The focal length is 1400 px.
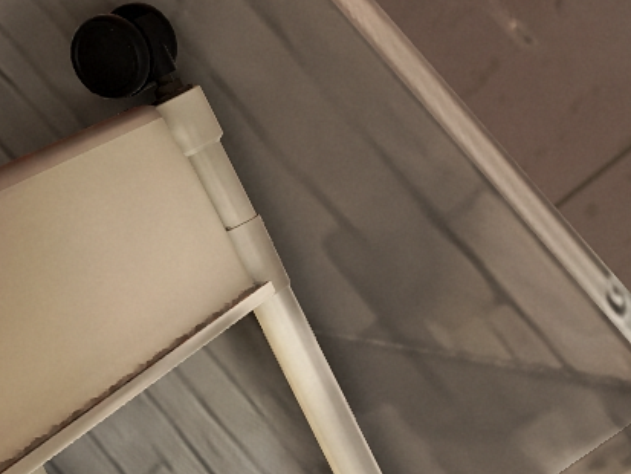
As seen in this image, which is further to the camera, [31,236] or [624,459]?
[624,459]

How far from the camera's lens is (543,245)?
454mm

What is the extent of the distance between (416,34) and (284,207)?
0.503 m

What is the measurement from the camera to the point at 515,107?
958 millimetres

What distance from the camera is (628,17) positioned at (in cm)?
89.8

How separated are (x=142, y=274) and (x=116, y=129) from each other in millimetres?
50

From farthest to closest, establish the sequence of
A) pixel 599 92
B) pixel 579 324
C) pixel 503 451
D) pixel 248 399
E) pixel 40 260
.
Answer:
1. pixel 599 92
2. pixel 248 399
3. pixel 503 451
4. pixel 579 324
5. pixel 40 260

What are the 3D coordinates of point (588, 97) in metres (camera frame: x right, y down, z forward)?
(0.182, -0.093, 0.930)

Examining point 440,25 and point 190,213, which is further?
point 440,25

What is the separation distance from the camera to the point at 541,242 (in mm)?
454

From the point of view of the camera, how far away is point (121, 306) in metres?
0.430

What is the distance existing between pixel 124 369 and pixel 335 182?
0.348ft

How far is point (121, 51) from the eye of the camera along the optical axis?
0.471 m

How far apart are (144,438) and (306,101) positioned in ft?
0.559

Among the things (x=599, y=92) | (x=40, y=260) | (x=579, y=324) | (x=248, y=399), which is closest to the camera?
(x=40, y=260)

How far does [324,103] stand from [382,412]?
0.116m

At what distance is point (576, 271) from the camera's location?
45.7cm

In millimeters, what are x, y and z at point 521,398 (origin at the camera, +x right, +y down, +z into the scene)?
(70, 55, 479)

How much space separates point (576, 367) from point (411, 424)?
0.070m

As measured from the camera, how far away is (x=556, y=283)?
0.457 m

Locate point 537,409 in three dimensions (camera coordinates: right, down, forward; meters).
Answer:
(0.075, 0.058, 0.477)

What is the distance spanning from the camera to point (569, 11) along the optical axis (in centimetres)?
91.6

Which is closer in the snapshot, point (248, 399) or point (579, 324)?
point (579, 324)
